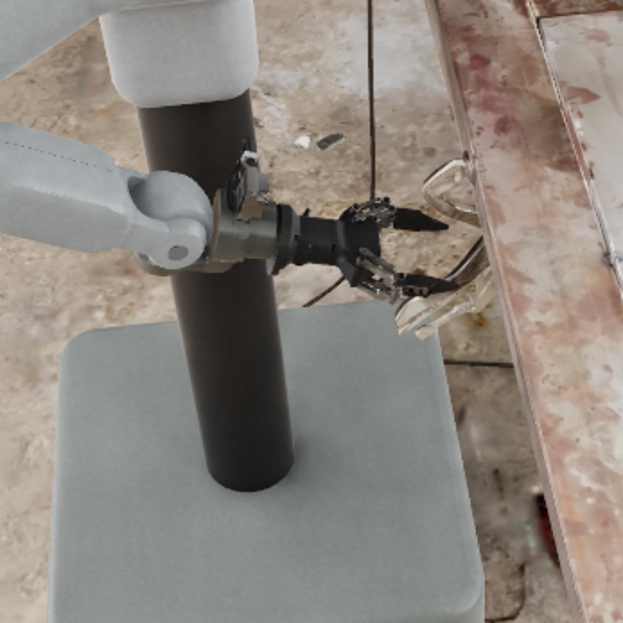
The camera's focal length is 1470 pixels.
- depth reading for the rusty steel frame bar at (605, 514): 118 cm.
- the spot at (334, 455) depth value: 212 cm.
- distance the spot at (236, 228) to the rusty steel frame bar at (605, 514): 50 cm.
